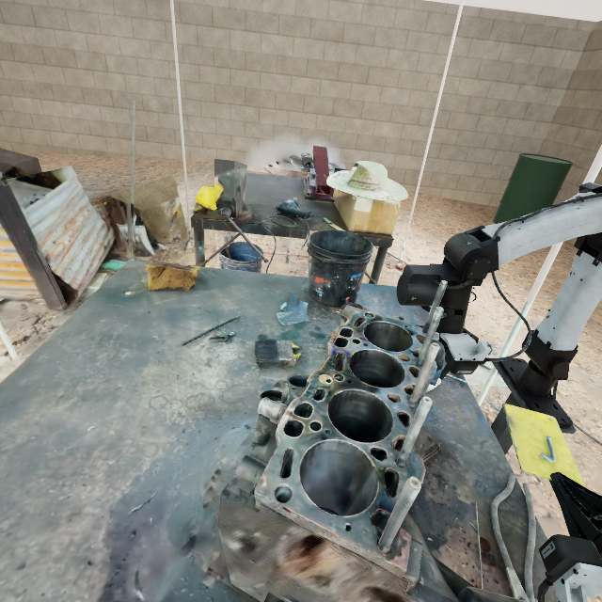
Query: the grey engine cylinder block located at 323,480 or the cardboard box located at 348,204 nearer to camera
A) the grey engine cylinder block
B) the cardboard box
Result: A) the grey engine cylinder block
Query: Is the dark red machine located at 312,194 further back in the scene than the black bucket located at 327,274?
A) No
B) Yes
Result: B) Yes
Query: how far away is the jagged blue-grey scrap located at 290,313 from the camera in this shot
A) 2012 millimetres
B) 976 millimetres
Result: B) 976 millimetres
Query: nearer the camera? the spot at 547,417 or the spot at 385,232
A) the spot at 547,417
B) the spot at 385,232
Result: A) the spot at 547,417
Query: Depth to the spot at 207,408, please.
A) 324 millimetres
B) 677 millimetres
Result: B) 677 millimetres
